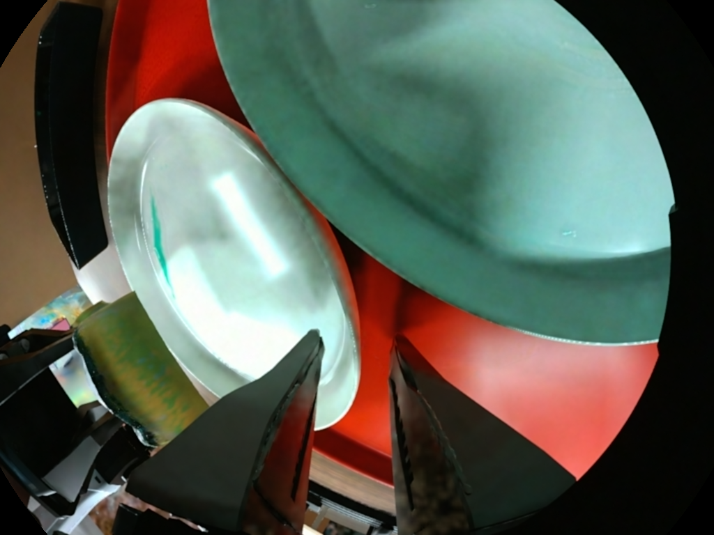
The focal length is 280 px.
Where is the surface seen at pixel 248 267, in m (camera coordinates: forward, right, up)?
(0.118, -0.048, 0.000)

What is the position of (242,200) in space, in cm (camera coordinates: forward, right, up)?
(10.2, -4.5, 2.6)

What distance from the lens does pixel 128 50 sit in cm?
8.7

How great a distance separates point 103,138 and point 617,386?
36.1 centimetres

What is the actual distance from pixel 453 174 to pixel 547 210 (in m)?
0.027

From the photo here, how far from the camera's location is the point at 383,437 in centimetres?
14.8

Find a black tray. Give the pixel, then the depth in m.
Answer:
(65, 200), 0.149 m

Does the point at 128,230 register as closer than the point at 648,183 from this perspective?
No

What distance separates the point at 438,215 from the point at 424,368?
0.042 m

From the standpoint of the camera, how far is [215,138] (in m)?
0.094

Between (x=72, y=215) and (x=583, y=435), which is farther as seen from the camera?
(x=72, y=215)

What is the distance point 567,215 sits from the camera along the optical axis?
0.193 ft

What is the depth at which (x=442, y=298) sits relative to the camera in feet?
0.224

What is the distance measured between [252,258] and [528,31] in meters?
0.122

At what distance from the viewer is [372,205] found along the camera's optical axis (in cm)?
7.4

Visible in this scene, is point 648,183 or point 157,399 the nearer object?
point 648,183

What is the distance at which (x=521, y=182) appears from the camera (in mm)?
61

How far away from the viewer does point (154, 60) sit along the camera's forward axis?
9.2cm
